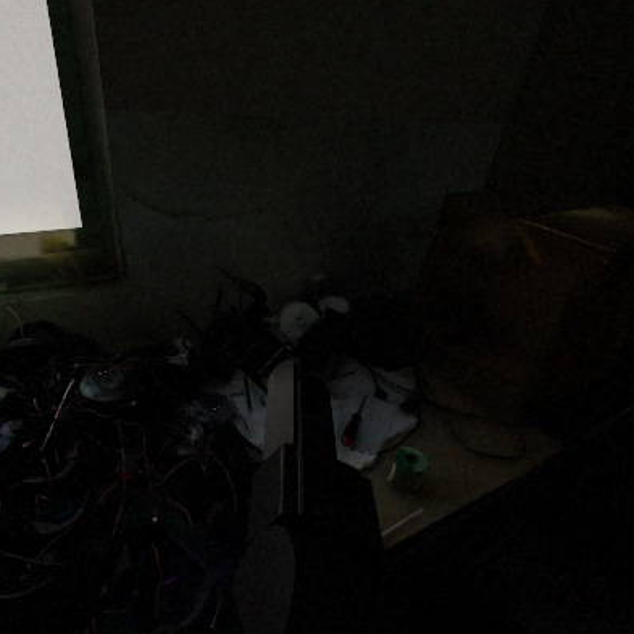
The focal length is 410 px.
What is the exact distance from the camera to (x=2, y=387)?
0.61m

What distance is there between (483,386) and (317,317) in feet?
1.40

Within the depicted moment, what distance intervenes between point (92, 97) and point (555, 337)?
1.00m

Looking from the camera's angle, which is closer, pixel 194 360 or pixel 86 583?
pixel 86 583

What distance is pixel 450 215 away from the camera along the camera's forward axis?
38.85 inches

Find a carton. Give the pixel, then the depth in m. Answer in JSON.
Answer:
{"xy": [520, 262], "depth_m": 0.885}

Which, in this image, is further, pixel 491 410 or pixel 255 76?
pixel 491 410

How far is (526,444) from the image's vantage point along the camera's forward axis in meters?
0.90

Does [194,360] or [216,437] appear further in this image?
[194,360]

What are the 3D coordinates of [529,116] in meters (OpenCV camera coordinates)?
(0.663, -0.629, 1.449)

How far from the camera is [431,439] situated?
2.836ft

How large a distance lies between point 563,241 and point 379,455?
51.6cm

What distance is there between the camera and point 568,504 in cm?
106.3

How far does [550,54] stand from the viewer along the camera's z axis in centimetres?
135.9

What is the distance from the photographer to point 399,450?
0.74 meters

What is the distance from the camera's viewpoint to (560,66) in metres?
1.42

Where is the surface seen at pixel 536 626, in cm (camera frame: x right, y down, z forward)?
(47.9, 70.0, 96.6)

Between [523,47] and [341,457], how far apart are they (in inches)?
49.03
